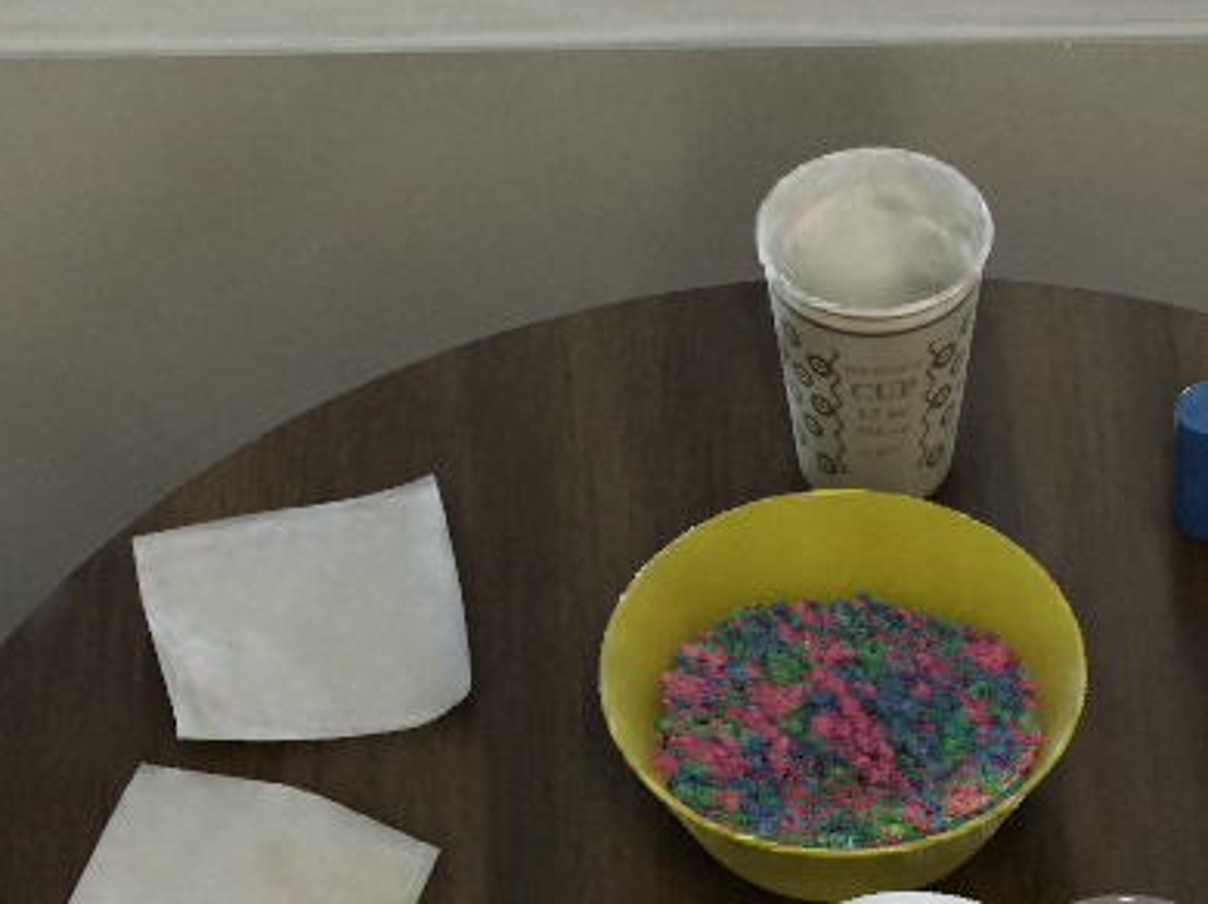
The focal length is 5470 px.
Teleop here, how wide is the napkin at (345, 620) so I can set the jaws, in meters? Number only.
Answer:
0.12
